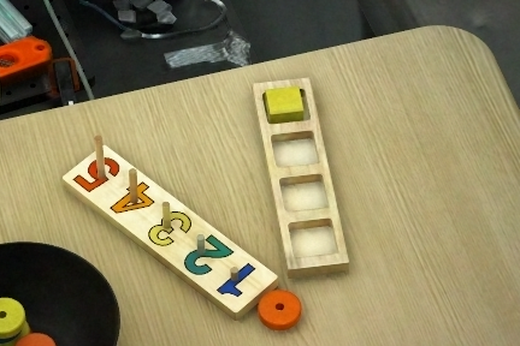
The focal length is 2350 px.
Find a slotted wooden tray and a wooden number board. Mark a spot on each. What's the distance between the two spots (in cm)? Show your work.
Slotted wooden tray: pixel (312, 237), depth ≈ 206.0 cm
Wooden number board: pixel (120, 206), depth ≈ 207.4 cm
Offset across the image ≈ 17.1 cm
Depth offset = 207.4 - 206.0 = 1.4 cm
Distance = sqrt(offset across the image^2 + depth offset^2) = sqrt(17.1^2 + 1.4^2) = 17.2 cm
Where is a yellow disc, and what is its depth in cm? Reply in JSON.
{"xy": [7, 310], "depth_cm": 196.5}
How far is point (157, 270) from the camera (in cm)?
204.4
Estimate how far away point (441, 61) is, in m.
2.187
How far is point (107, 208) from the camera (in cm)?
207.2
